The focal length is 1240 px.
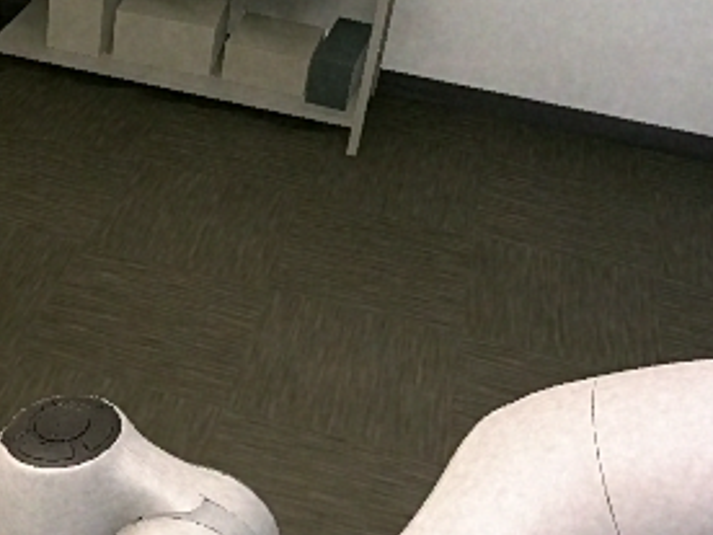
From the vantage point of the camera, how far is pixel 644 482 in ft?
1.94

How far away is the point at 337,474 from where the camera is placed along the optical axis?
2.66m

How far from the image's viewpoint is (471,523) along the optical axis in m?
0.61

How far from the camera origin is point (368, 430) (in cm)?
280.1

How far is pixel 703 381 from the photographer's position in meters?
0.61

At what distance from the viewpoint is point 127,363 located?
9.279ft

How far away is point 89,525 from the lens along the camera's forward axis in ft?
2.29

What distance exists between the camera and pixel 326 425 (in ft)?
9.14

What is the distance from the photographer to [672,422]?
59.6 centimetres
